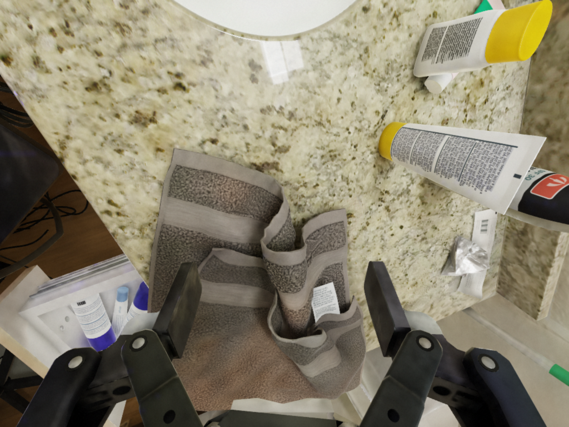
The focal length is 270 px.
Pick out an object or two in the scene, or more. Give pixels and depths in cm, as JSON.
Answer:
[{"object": "white tube", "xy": [497, 166], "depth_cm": 21.0}]

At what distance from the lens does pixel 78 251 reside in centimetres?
112.0

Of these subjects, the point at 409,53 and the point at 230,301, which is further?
the point at 230,301

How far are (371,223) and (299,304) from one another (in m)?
0.16

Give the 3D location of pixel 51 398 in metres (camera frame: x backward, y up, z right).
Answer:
(-0.080, -0.055, -0.069)

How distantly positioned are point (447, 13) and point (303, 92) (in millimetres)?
178

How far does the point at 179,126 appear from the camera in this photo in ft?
0.89

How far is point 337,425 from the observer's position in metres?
0.09

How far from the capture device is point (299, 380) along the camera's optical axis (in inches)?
17.54

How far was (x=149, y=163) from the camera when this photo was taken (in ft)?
0.91

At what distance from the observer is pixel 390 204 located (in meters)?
0.38

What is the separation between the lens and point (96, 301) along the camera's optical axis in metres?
0.43

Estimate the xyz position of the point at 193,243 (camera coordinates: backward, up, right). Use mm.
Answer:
(-311, -35, -105)

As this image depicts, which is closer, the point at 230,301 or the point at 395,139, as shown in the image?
the point at 395,139

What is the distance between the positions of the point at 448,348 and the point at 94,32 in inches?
12.70

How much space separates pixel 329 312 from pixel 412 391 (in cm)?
31.0

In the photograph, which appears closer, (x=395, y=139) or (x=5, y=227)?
(x=395, y=139)

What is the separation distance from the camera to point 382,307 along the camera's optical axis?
0.11 meters
